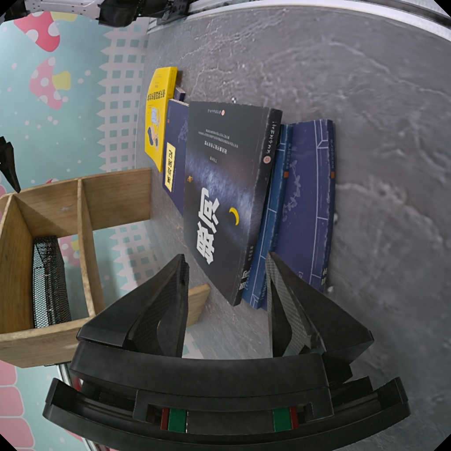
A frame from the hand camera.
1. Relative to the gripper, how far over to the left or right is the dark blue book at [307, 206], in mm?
61 mm to the right or so.
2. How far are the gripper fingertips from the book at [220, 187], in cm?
About 10 cm straight-line.
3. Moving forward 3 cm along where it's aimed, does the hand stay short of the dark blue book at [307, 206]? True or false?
True
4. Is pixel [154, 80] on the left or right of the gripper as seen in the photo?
Left.
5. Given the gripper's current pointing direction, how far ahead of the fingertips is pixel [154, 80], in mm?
Approx. 375 mm.
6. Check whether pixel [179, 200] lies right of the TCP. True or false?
False
